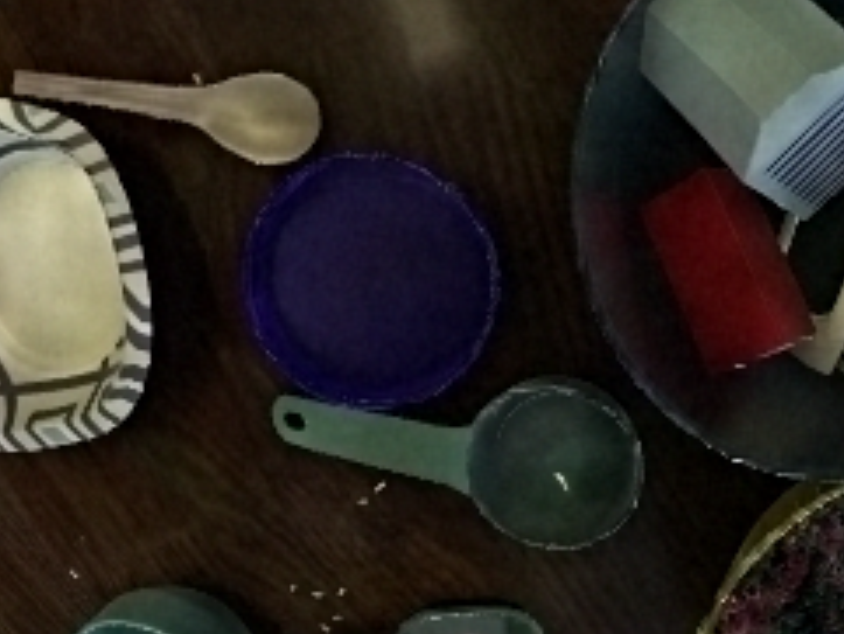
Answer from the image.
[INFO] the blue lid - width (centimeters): 9.7
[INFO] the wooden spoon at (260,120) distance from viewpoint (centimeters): 26.8
